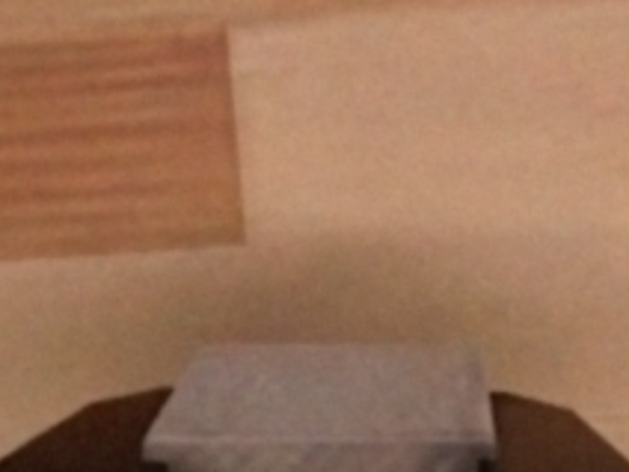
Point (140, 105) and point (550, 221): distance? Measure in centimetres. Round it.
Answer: 6cm
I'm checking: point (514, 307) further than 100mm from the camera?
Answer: yes
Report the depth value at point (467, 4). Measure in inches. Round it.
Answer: 7in
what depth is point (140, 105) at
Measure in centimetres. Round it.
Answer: 18cm
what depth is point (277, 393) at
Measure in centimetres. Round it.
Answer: 12cm
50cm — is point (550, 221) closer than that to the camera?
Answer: yes
